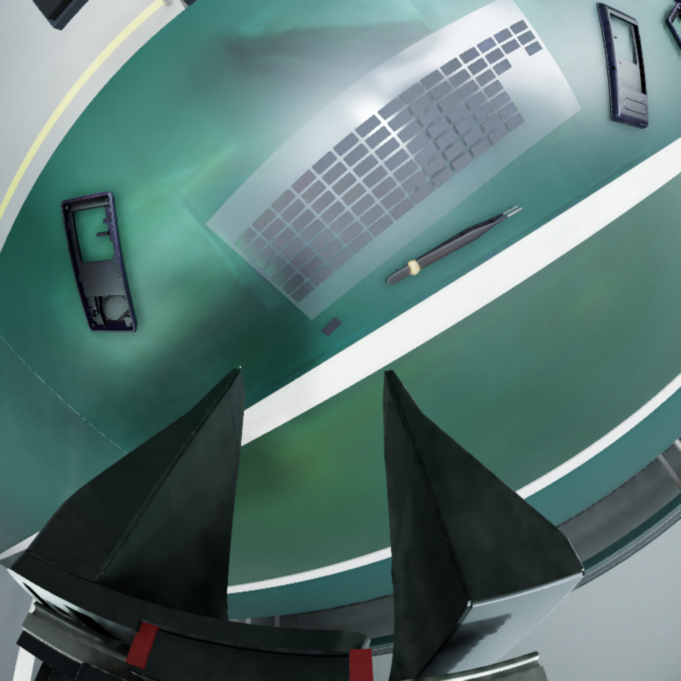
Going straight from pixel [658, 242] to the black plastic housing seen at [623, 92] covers 188 mm.
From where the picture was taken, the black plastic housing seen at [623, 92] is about 164 mm away.
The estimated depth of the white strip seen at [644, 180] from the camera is 218 mm.
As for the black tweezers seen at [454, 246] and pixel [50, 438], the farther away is pixel [50, 438].
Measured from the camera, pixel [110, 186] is 204 mm away.
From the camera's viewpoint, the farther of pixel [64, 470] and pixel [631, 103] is pixel [64, 470].
